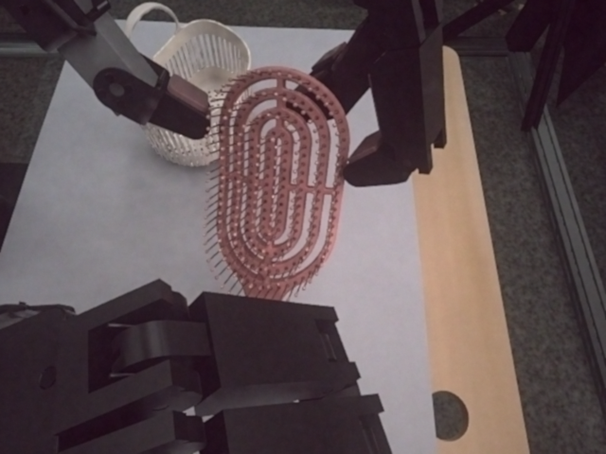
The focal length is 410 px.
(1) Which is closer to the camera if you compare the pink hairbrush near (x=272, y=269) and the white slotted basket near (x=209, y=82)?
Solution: the pink hairbrush
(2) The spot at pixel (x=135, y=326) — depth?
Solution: approx. 102 millimeters
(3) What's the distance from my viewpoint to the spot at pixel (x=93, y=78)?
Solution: approx. 179 millimeters
